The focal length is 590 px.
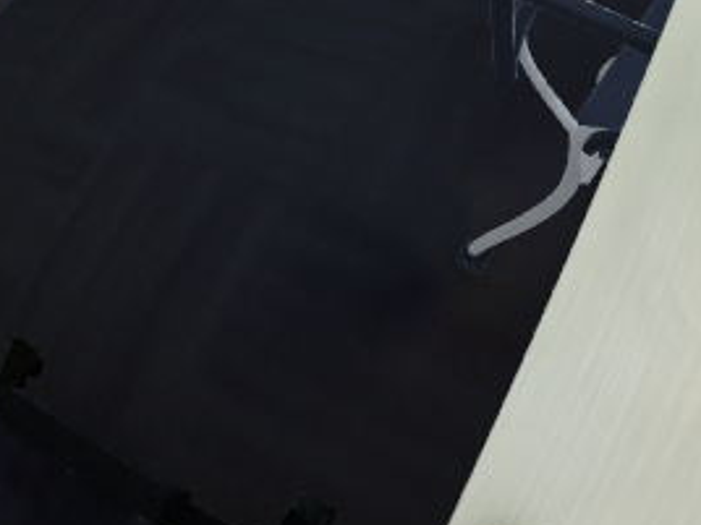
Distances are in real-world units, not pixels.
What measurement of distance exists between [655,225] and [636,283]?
4.1cm

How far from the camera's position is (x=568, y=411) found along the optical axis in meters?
0.281

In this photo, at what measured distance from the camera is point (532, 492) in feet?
0.877

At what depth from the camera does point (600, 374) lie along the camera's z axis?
0.285 metres

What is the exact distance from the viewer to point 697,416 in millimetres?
263

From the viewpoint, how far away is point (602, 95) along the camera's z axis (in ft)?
2.329

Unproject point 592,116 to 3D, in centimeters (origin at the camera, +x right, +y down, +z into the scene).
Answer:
(30.0, -19.6, 69.9)

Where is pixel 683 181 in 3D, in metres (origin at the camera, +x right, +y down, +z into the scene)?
(0.202, -0.056, 0.323)

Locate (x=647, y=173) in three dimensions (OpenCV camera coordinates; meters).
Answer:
(0.179, -0.060, 0.330)

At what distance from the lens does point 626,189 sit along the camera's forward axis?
0.328m

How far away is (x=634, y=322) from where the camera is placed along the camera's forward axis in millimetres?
293

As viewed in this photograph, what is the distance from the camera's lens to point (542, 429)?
0.280 meters

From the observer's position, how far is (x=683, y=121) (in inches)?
13.44
